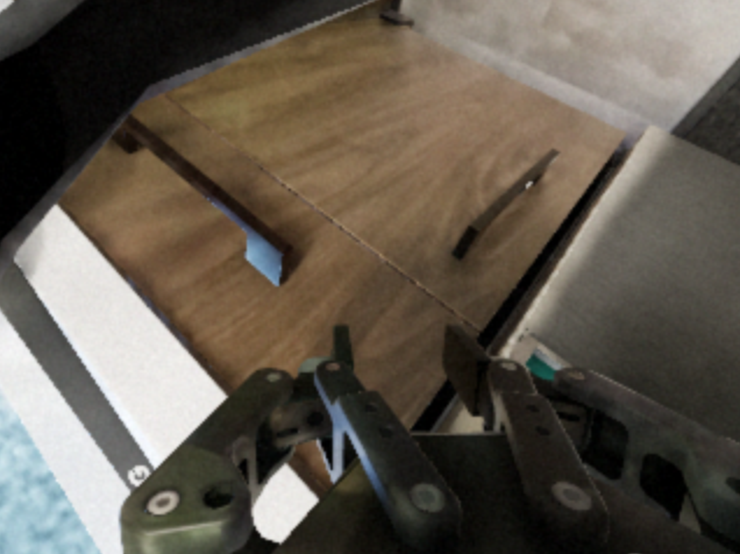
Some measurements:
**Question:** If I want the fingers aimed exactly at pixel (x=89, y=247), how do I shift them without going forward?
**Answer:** Correction is 178 millimetres to the left and 29 millimetres up.

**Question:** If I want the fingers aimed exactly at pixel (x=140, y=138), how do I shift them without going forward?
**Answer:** Correction is 173 millimetres to the left and 102 millimetres up.

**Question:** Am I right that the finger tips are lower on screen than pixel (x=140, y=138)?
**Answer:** Yes.

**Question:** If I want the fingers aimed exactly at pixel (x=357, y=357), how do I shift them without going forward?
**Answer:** Correction is 11 millimetres to the left and 38 millimetres down.

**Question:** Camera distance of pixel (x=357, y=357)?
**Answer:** 239 millimetres.

